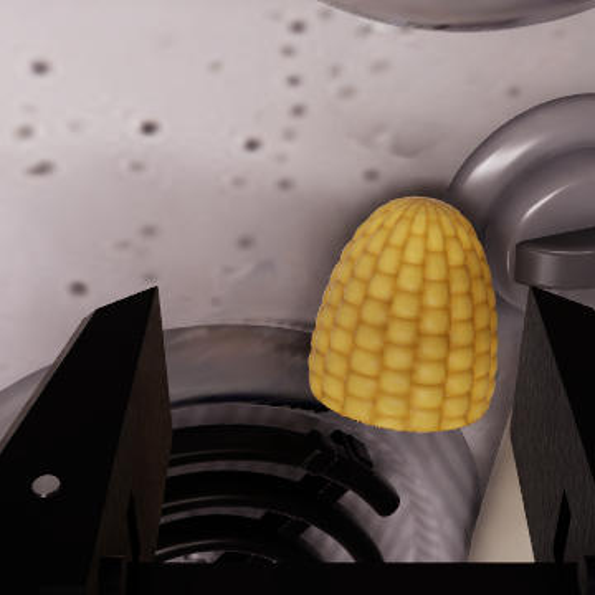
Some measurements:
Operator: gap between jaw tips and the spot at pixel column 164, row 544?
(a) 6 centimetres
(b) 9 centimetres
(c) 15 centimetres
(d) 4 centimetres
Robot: b
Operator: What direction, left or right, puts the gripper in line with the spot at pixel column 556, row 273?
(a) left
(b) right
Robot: b
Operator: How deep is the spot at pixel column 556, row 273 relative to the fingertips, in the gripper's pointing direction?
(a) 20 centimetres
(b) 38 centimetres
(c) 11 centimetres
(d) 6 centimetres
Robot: d
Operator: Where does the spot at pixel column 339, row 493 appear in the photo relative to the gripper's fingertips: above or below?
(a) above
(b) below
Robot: b
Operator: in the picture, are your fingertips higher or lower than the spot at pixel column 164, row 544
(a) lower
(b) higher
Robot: b
